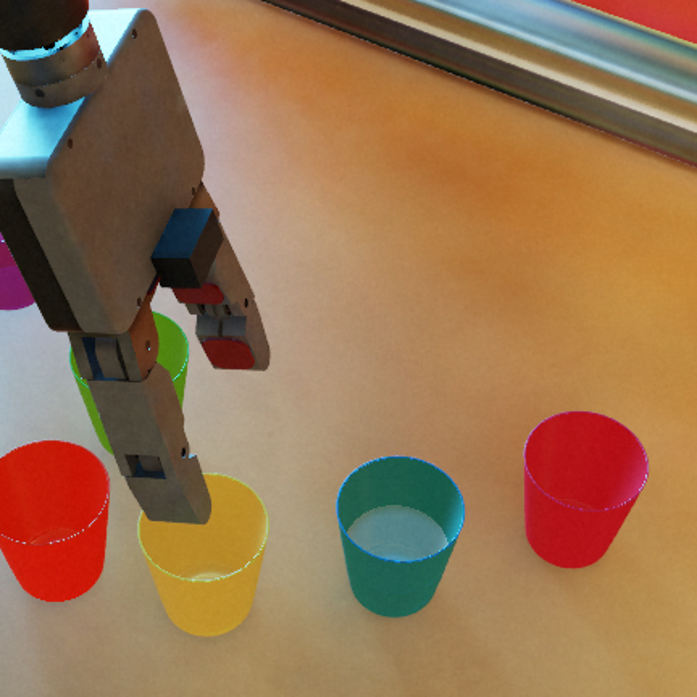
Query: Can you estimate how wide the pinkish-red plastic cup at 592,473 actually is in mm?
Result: ~75 mm.
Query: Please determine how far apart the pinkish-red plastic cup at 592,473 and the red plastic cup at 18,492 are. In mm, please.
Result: ~372 mm.
